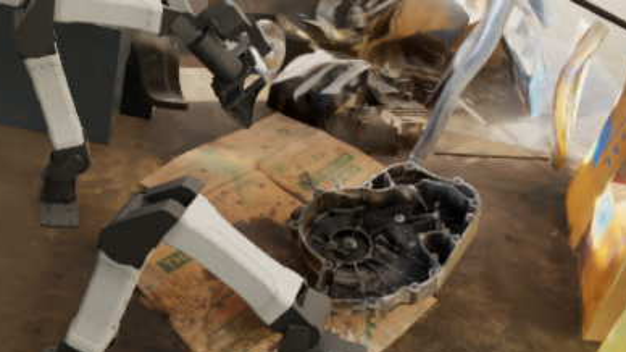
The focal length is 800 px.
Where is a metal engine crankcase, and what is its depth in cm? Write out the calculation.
Pixel: (362, 270)
Endpoints: (308, 263), (480, 212)
Size in pixels = sqrt((480 - 308)^2 + (263 - 212)^2) = 179 px
Real size ≈ 37.5 cm
Distance = focal length * real size / size in pixels = 800 * 37.5 / 179 = 167.6 cm
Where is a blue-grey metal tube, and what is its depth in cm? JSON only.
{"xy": [488, 39], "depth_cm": 191.5}
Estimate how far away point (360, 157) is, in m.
1.970
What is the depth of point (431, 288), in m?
1.555
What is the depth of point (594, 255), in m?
1.835
